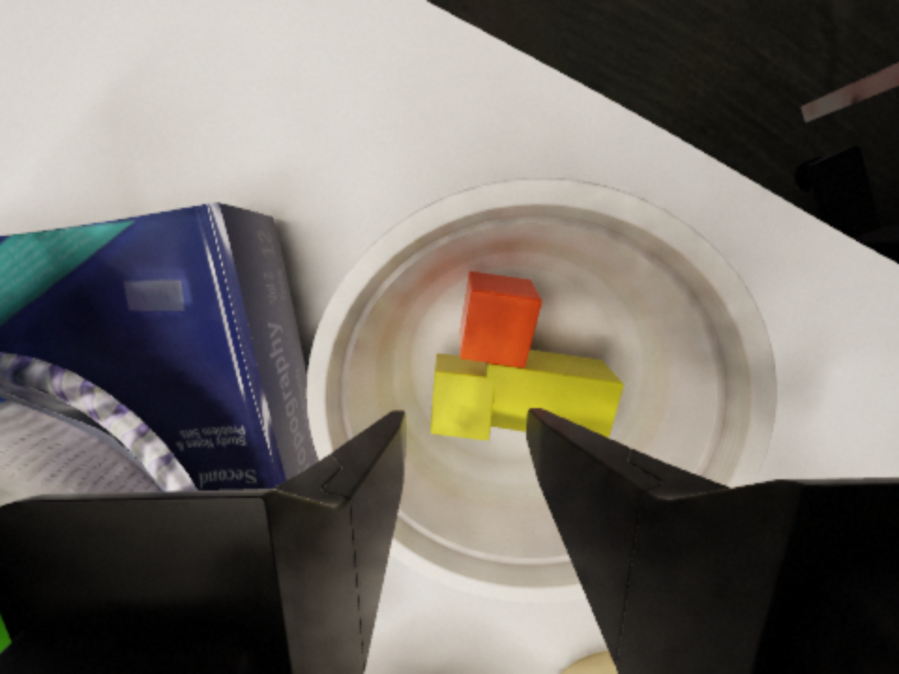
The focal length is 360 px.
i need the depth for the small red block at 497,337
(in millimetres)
143
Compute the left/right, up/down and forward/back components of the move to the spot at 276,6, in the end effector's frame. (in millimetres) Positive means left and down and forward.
77, -153, 89
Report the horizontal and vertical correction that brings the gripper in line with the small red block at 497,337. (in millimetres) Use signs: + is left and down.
-16, -17
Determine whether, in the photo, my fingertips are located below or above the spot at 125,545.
above
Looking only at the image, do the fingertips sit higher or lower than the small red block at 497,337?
lower
